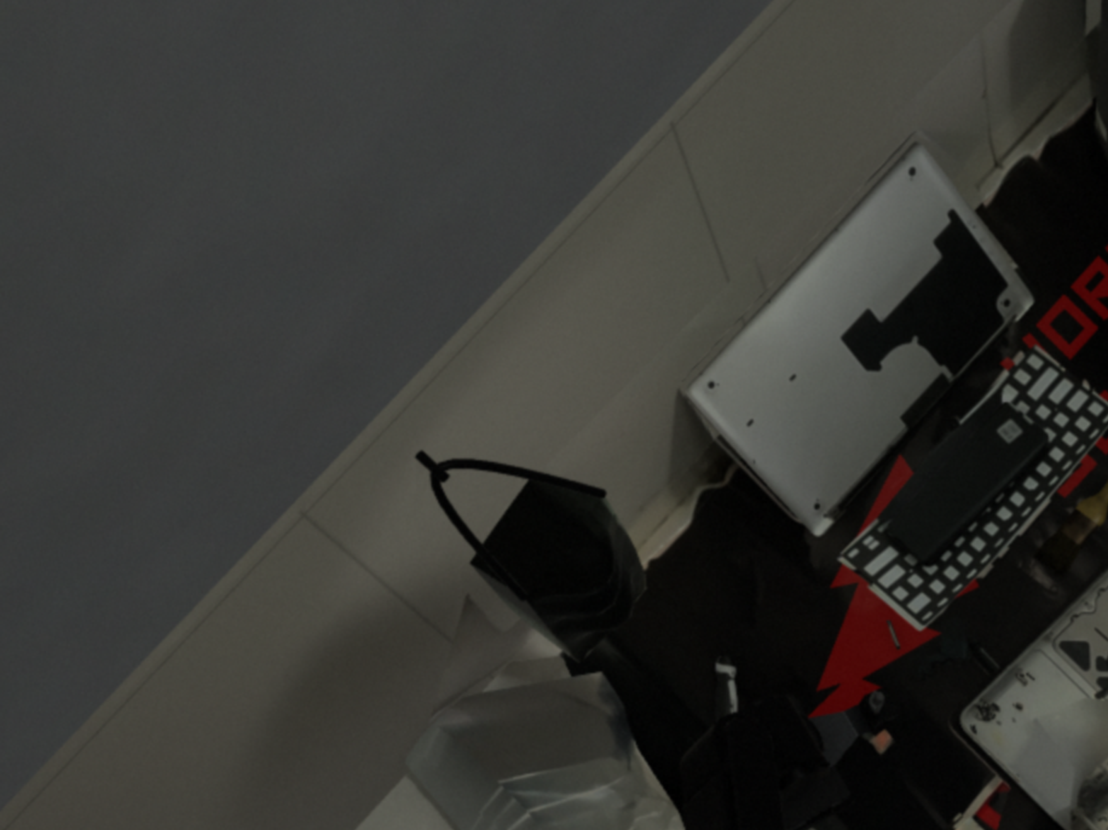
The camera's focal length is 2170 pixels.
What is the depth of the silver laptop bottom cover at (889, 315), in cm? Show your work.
Actual span ≈ 33.3 cm
Edge pixels: (750, 466), (980, 218)
Apparent span = √((980 - 750)² + (466 - 218)²) = 338 px
Depth = focal length × actual span / apparent span = 2170 × 33.3 / 338 = 213.8 cm
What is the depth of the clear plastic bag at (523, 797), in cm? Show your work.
Actual span ≈ 18.5 cm
Edge pixels: (462, 829), (635, 741)
Apparent span = √((635 - 462)² + (829 - 741)²) = 194 px
Depth = focal length × actual span / apparent span = 2170 × 18.5 / 194 = 206.9 cm
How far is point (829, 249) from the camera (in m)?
2.064
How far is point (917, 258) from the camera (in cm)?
210.9
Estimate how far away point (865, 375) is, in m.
2.114
